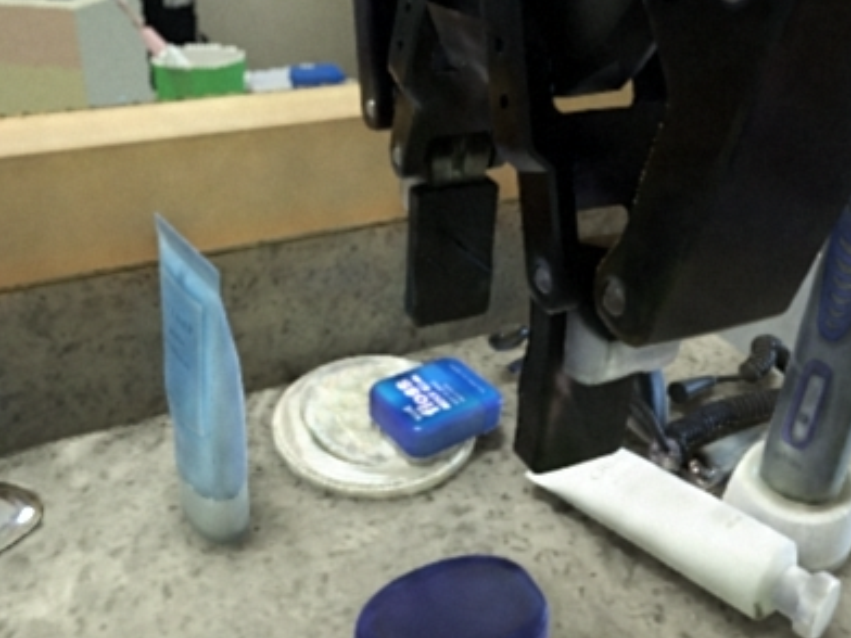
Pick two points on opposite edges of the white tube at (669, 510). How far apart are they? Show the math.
True size ≈ 3.0 cm
Edges: (644, 551), (686, 484)
Apparent size = √((686 - 644)² + (551 - 484)²) = 79 px
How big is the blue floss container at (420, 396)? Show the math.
True size ≈ 5.3 cm
Edges: (381, 429), (486, 381)
Apparent size = √((486 - 381)² + (429 - 381)²) = 115 px
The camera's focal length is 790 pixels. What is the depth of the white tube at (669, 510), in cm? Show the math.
Distance from the camera = focal length × true size / apparent size = 790 × 3.0 / 79 = 30.0 cm
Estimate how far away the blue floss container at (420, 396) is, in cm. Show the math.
Distance from the camera = focal length × true size / apparent size = 790 × 5.3 / 115 = 36.4 cm
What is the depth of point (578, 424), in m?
0.151
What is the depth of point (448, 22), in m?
0.146
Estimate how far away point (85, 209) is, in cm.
31.9
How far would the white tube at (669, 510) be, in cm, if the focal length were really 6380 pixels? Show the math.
Distance from the camera = focal length × true size / apparent size = 6380 × 3.0 / 79 = 242.3 cm
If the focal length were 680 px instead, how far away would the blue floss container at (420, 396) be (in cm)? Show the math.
Distance from the camera = focal length × true size / apparent size = 680 × 5.3 / 115 = 31.3 cm
